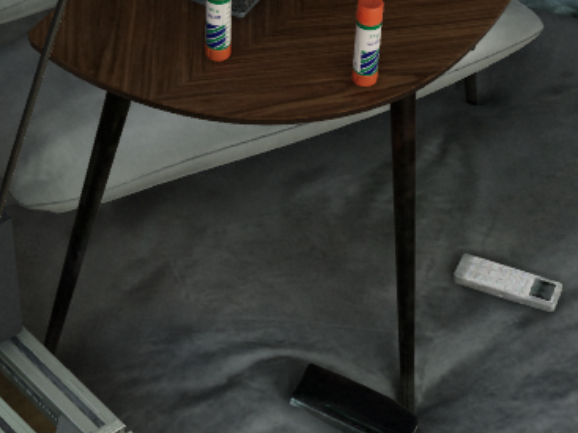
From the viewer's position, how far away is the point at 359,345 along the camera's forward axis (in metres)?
2.25

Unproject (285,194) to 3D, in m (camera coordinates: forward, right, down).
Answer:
(2.458, -0.004, -0.031)

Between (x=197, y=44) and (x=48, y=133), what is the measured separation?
434 millimetres

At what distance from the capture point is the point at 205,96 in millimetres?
1866

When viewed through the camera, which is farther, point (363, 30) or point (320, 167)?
point (320, 167)

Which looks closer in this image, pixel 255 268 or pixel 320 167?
pixel 255 268

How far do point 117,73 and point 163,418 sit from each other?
0.48m

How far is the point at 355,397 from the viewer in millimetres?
2156

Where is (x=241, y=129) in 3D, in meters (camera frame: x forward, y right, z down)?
(2.384, -0.063, -0.116)

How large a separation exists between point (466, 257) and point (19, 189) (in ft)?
1.95

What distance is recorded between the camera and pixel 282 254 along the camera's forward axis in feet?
7.77

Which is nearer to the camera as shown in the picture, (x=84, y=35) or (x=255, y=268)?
(x=84, y=35)

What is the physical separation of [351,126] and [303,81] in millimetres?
689

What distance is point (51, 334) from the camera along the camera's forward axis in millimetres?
2248

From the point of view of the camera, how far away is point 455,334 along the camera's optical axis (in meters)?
2.29

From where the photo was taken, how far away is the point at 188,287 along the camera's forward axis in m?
2.31

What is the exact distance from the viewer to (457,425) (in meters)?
2.19

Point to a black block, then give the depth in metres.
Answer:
(366, 413), 2.147 metres
